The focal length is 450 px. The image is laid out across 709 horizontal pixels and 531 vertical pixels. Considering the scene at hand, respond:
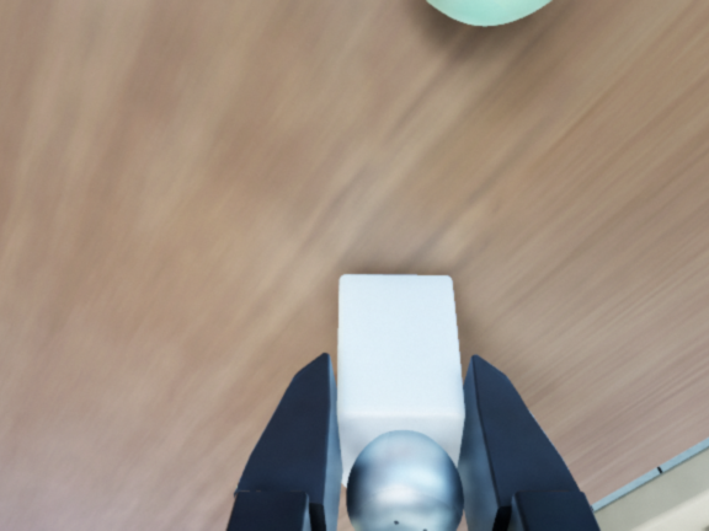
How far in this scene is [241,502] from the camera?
0.075 m

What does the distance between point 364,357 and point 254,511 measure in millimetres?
47

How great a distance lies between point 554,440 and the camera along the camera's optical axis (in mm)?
187

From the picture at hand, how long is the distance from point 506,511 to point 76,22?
0.470 feet

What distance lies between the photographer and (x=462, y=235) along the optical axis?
0.453 feet

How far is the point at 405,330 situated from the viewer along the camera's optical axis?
0.121 metres

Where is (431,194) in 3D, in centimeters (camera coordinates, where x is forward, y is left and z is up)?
(13.2, -2.3, 2.1)

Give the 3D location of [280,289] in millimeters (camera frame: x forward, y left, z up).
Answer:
(151, 25, -8)

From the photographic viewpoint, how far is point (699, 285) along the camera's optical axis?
144 millimetres

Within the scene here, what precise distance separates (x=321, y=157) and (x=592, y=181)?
7.9 cm

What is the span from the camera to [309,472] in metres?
0.081

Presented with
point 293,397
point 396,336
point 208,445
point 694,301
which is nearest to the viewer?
point 293,397

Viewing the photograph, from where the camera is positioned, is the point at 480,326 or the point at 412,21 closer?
the point at 412,21

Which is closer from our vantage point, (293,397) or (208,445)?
(293,397)

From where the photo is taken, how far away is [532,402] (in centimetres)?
17.5

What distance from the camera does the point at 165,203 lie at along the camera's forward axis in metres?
0.136

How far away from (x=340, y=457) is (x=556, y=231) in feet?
0.303
